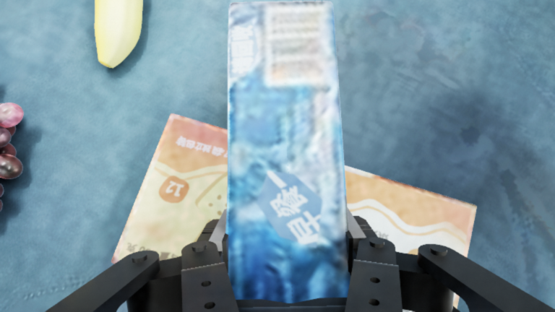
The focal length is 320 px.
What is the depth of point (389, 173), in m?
0.242
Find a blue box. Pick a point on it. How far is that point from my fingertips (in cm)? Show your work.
Where the fingertips would meet: at (285, 230), depth ≈ 15.1 cm
Blue box: at (282, 227), depth ≈ 12.3 cm
Ahead = object depth - fingertip depth = 12.3 - 15.1 = -2.8 cm
Right of the fingertips ≈ -0.2 cm
Down from the fingertips ≈ -0.8 cm
Distance = √(ahead² + right² + down²) = √((-2.8)² + (-0.2)² + (-0.8)²) = 2.9 cm
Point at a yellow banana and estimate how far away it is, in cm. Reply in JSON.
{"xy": [114, 31], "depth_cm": 23.5}
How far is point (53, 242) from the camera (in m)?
0.235
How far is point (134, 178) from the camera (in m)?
0.243
